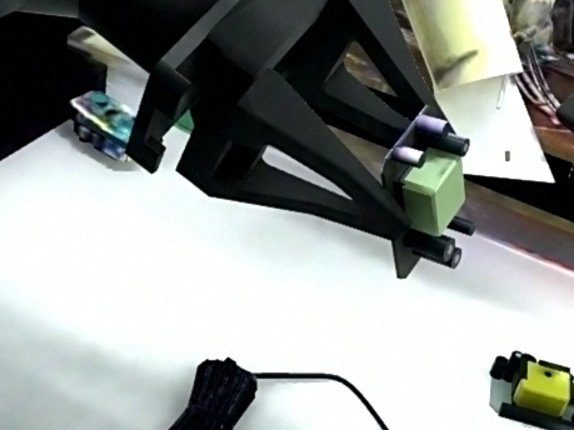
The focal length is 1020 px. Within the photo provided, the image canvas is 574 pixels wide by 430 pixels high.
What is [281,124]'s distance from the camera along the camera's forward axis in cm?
34.5

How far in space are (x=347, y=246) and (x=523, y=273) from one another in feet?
0.354

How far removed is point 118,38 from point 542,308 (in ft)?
1.085

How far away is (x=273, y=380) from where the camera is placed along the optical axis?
517mm

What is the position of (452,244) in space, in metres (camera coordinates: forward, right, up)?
(0.388, 0.062, -0.011)

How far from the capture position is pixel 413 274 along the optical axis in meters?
0.607

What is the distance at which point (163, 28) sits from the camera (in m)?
0.364

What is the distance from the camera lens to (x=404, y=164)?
37.3 cm

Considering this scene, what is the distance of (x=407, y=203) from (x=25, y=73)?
362 mm

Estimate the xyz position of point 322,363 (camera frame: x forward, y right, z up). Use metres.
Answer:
(0.533, 0.018, -0.077)

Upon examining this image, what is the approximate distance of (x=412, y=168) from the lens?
371mm

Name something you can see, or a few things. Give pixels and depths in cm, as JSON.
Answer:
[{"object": "black cord", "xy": [215, 383], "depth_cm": 49.2}, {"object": "circuit board", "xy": [548, 404], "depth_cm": 52.2}]

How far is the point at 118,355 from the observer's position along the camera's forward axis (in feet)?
1.677

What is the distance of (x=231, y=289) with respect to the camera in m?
0.568
